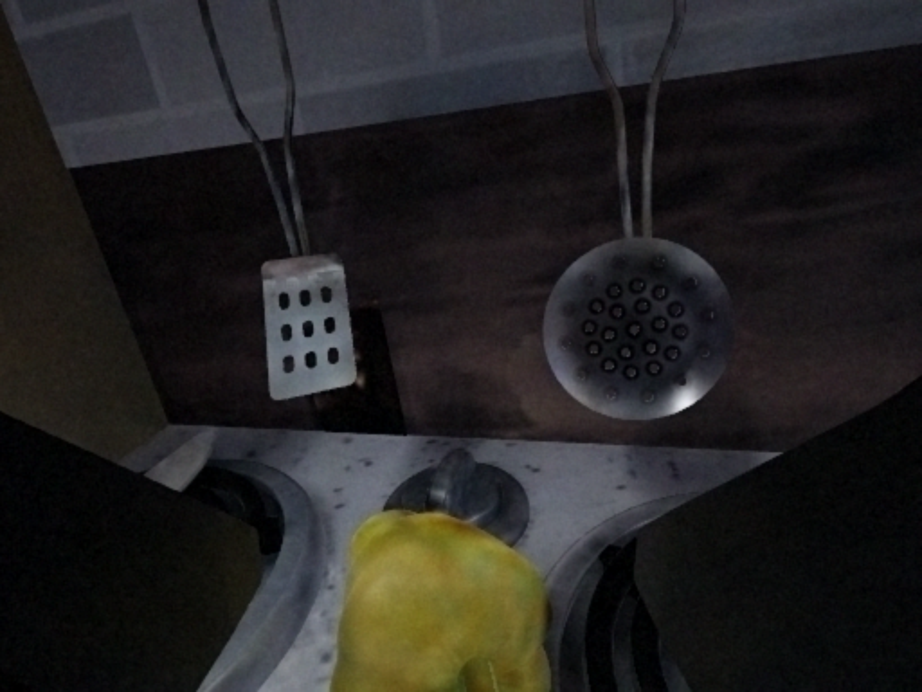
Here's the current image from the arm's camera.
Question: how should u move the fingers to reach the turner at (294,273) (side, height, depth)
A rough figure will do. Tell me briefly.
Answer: It's 5 cm left, 5 cm up and 7 cm forward.

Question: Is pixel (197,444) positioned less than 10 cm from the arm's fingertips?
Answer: no

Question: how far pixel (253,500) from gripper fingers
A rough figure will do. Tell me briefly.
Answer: Approximately 11 cm.

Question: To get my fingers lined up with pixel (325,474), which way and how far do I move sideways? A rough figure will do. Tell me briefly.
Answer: Around 6 cm left.

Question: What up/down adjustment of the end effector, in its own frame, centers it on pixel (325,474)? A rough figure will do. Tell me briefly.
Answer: Move 4 cm down.

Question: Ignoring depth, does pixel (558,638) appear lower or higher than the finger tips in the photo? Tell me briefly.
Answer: In the photo, pixel (558,638) appears lower than the finger tips.

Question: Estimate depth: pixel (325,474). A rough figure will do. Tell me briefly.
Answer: About 22 cm.

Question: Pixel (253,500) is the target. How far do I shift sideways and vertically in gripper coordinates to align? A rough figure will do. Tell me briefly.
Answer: Go 7 cm left and 3 cm down.

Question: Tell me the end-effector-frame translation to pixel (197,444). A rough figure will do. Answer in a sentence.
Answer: It's 11 cm left, 3 cm down and 11 cm forward in the gripper's frame.

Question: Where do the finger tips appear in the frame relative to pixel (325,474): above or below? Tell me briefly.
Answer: The finger tips appear below pixel (325,474) in the frame.

